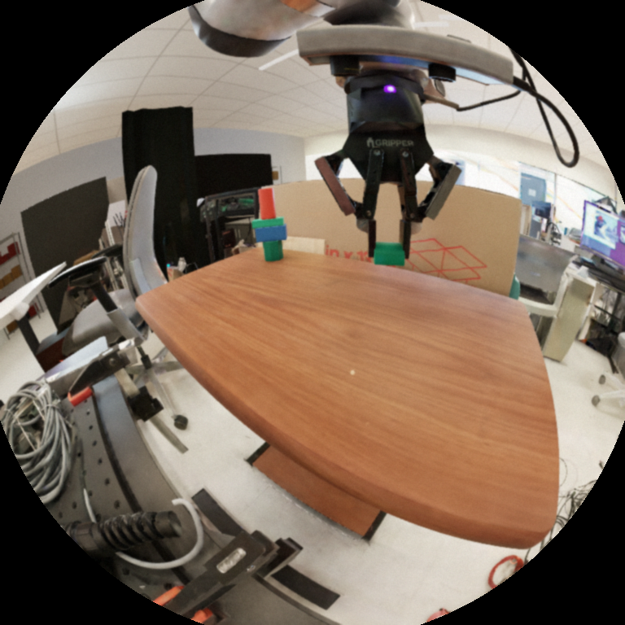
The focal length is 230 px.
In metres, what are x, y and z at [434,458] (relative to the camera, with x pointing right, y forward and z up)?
(0.073, 0.103, -0.087)

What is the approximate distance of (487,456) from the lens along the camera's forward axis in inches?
3.66

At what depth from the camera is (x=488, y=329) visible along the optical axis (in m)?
0.206

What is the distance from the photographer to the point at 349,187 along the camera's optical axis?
408mm

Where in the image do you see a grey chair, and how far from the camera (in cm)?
[138, 259], 64.1 cm

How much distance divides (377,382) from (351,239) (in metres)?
0.340

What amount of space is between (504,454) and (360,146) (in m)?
0.260

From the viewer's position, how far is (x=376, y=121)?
13.2 centimetres

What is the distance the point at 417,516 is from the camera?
7.9cm

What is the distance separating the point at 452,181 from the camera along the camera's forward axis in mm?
153

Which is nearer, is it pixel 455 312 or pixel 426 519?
pixel 426 519

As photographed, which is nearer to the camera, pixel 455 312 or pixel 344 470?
pixel 344 470

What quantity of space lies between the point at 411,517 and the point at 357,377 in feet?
0.363

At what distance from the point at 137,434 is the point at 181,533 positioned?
125mm

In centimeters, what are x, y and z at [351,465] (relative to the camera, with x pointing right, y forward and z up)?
(2.2, 10.8, -8.7)

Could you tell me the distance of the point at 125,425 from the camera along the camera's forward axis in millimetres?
160

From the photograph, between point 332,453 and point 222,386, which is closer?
point 332,453

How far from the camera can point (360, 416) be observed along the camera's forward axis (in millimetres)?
138
